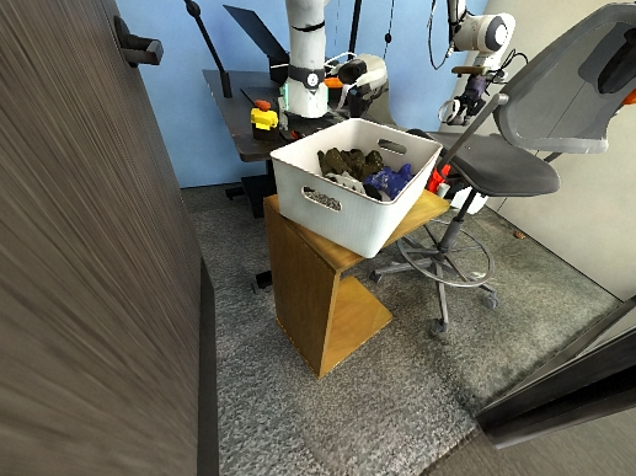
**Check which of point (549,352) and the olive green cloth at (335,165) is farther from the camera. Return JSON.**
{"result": "point (549,352)"}

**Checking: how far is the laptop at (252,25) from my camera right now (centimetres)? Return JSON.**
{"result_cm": 106.3}

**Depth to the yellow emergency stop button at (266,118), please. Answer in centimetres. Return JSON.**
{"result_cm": 74.7}

